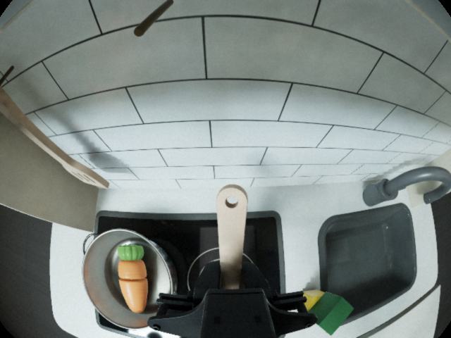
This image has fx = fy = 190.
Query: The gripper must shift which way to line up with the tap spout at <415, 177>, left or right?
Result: right
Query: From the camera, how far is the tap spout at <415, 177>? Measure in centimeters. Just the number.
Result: 15.5
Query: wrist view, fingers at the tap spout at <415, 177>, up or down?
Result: up
